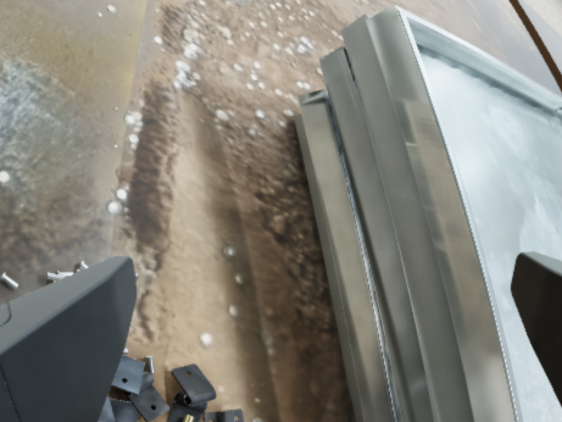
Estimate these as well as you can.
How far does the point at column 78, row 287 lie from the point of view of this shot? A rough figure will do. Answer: 8cm from the camera.
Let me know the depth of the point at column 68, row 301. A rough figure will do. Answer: The point at column 68, row 301 sits about 8cm away.
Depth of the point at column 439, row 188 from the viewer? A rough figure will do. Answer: Depth: 30cm.
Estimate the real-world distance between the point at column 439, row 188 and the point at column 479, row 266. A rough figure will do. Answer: Just about 5cm.
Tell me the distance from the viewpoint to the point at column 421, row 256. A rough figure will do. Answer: Roughly 31cm.
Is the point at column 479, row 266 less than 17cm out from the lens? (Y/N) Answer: N
